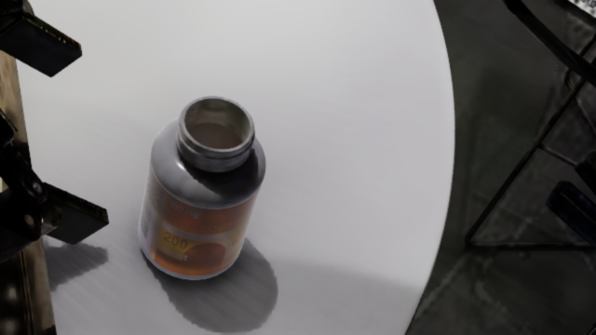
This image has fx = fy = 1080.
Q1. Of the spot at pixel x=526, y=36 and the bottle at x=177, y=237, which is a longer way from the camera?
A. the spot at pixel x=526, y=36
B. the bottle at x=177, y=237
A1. A. the spot at pixel x=526, y=36

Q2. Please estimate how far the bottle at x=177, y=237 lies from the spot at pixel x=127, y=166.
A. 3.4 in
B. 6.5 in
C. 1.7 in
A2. A. 3.4 in

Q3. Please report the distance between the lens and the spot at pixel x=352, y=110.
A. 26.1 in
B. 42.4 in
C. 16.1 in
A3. A. 26.1 in

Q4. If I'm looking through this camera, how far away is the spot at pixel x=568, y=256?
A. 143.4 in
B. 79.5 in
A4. B. 79.5 in

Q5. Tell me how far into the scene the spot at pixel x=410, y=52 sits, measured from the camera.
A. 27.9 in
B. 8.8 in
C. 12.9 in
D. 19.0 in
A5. A. 27.9 in

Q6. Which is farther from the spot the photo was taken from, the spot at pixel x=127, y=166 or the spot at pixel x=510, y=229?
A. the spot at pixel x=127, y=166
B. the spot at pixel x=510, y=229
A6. B. the spot at pixel x=510, y=229

